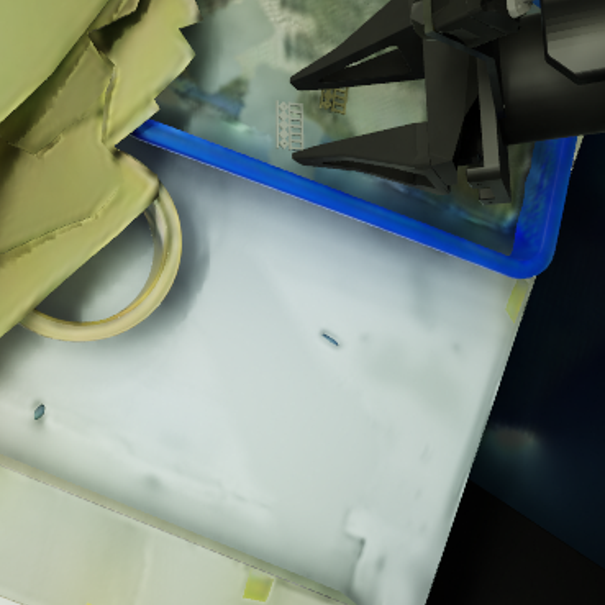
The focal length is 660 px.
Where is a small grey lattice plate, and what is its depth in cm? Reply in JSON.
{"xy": [282, 127], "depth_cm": 36.9}
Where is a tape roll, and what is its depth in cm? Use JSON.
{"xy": [35, 322], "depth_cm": 30.4}
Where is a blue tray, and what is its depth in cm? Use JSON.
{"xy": [525, 261], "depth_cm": 38.1}
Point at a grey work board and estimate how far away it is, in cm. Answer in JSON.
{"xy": [159, 576], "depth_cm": 30.4}
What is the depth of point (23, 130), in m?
0.29
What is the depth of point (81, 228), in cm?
31.3
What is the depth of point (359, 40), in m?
0.32
